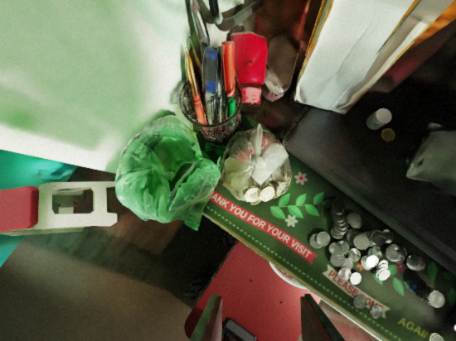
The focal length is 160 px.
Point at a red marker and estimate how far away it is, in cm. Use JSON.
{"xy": [227, 70], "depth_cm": 17.6}
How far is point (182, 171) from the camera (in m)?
0.24
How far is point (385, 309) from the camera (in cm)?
26.0
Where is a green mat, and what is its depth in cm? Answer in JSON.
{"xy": [304, 216], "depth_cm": 27.6}
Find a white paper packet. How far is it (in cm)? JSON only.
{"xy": [338, 75], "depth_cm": 20.4}
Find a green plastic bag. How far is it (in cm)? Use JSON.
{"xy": [157, 188], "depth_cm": 18.5}
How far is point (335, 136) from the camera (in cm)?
26.1
